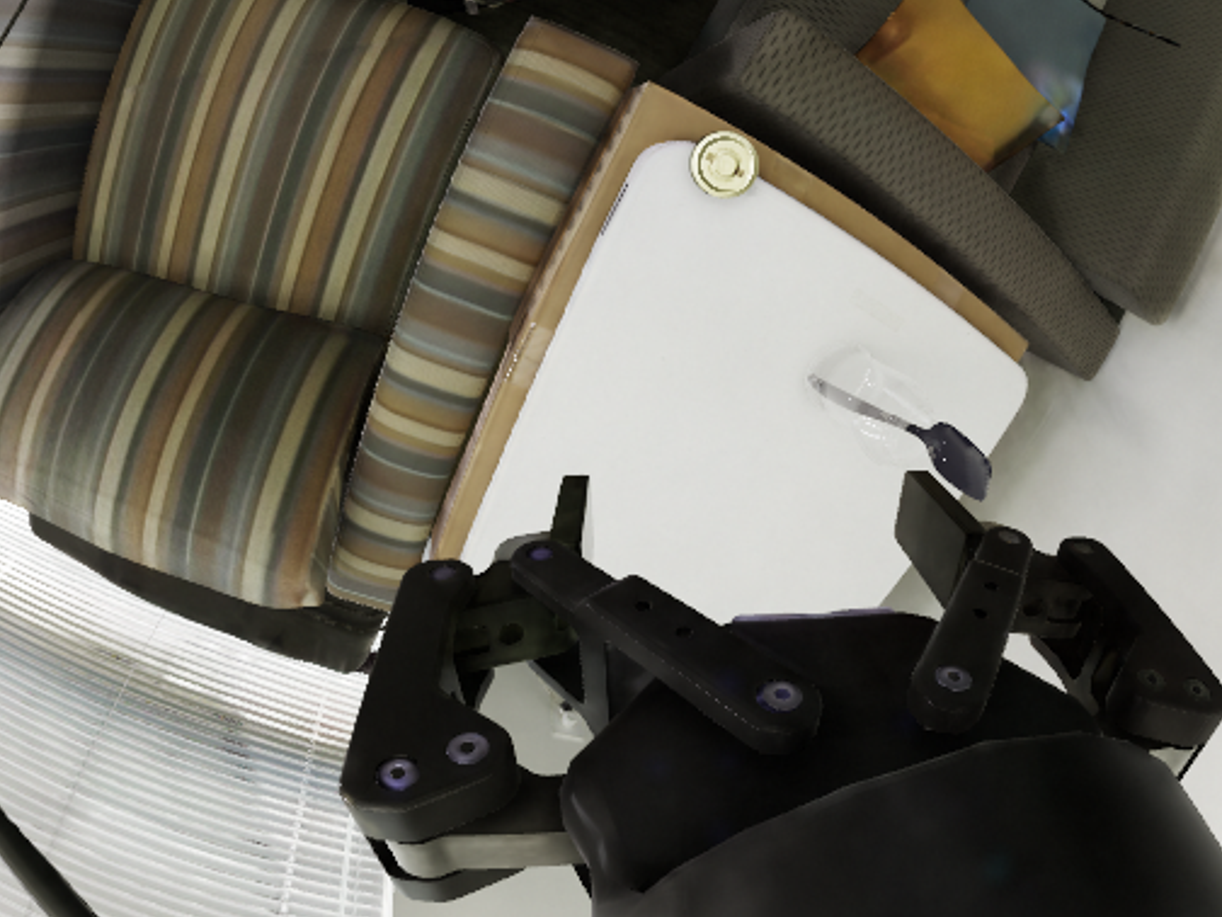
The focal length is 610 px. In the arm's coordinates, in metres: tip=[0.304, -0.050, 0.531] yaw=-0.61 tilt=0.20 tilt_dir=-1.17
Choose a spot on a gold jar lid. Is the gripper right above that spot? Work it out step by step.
Gold jar lid: at (714, 173)
Spot straight below the gripper: (582, 243)
Error right in the image ≈ 0.120 m
Error up in the image ≈ 0.069 m
Image right, in the arm's axes = (cos(yaw), sin(yaw)) = (cos(-0.61), sin(-0.61)) = (0.820, -0.573)
Image up, in the arm's axes = (-sin(yaw), cos(yaw)) = (0.573, 0.820)
Move = error right × image right + error up × image up = 0.120 × (0.820, -0.573) + 0.069 × (0.573, 0.820) = (0.138, -0.012) m
Target = tip + move = (0.304, -0.050) + (0.138, -0.012) = (0.442, -0.062) m
Length of the move = √(0.138² + (-0.012)²) = 0.139 m
Lined up (within 0.02 m)? 0.139 ≥ 0.02, so no
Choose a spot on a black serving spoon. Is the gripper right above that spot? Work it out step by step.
Black serving spoon: at (941, 437)
Spot straight below the gripper: (582, 243)
Error right in the image ≈ 0.297 m
Error up in the image ≈ -0.140 m
Image right, in the arm's axes = (cos(yaw), sin(yaw)) = (cos(-0.61), sin(-0.61)) = (0.820, -0.573)
Image up, in the arm's axes = (-sin(yaw), cos(yaw)) = (0.573, 0.820)
Move = error right × image right + error up × image up = 0.297 × (0.820, -0.573) + (-0.140) × (0.573, 0.820) = (0.163, -0.285) m
Target = tip + move = (0.304, -0.050) + (0.163, -0.285) = (0.467, -0.335) m
Length of the move = √(0.163² + (-0.285)²) = 0.328 m
Lined up (within 0.02 m)? 0.328 ≥ 0.02, so no
